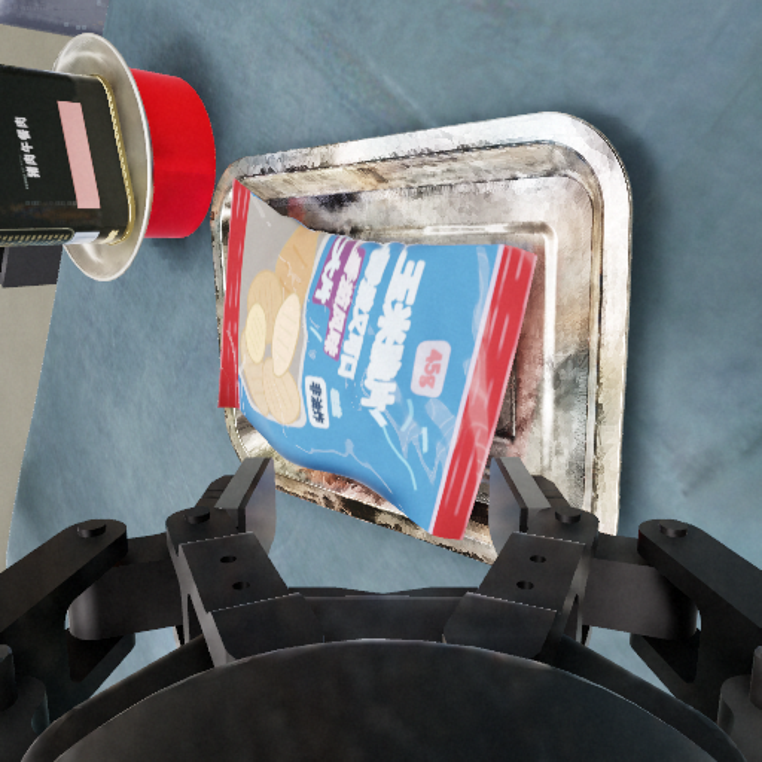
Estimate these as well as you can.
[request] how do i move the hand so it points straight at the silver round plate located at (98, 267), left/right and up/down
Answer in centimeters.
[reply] 18.1cm left / 4.4cm up
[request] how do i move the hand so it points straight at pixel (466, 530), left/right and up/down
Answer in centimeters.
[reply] 3.9cm right / 6.7cm down
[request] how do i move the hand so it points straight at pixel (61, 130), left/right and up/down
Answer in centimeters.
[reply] 17.6cm left / 12.1cm up
